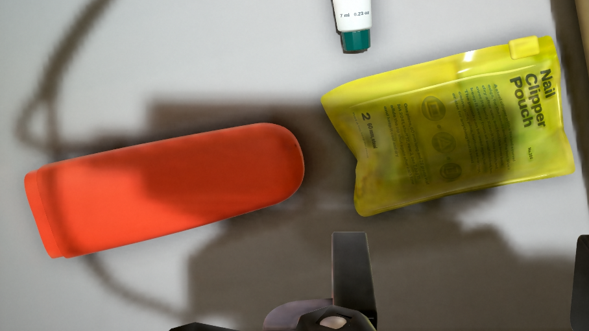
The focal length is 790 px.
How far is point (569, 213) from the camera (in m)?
0.353
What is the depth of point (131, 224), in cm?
34.0
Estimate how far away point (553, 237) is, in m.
0.356
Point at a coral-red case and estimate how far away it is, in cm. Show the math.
Position in the image: (84, 202)
Opposite edges: (33, 216), (302, 155)
Size in pixels = √((302 − 33)² + (216 − 155)²) = 276 px
True size ≈ 12.0 cm
Distance = focal length × true size ÷ size in pixels = 790 × 12.0 ÷ 276 = 34.3 cm
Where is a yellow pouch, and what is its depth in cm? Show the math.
Position in the image: (506, 93)
Opposite edges: (348, 147), (561, 102)
Size in pixels = √((561 − 348)² + (147 − 102)²) = 218 px
True size ≈ 9.2 cm
Distance = focal length × true size ÷ size in pixels = 790 × 9.2 ÷ 218 = 33.3 cm
